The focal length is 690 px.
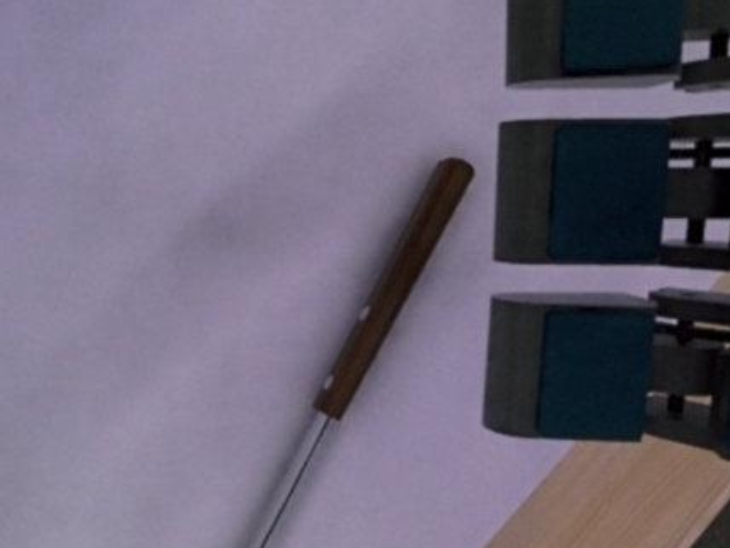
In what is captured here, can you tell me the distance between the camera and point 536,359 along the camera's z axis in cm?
12.1

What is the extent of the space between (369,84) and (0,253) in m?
0.139

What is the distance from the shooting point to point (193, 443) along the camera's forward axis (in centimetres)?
23.0

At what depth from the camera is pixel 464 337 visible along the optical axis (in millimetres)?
263

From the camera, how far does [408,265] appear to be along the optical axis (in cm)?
23.9

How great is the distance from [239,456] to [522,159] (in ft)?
0.518

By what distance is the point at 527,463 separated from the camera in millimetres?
268

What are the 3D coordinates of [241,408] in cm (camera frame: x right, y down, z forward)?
(-4.3, 4.7, 23.6)

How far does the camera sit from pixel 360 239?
252 mm

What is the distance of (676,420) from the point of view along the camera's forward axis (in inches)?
5.02

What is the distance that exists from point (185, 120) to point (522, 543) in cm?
21.5

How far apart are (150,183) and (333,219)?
64 millimetres

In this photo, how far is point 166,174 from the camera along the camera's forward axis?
23.2cm

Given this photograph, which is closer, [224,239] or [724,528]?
[224,239]

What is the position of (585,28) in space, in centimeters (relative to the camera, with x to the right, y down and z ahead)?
(3.5, -3.9, 11.6)

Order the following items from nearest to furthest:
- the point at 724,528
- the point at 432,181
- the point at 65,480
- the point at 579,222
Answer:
the point at 579,222
the point at 65,480
the point at 432,181
the point at 724,528

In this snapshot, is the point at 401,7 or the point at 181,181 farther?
the point at 401,7
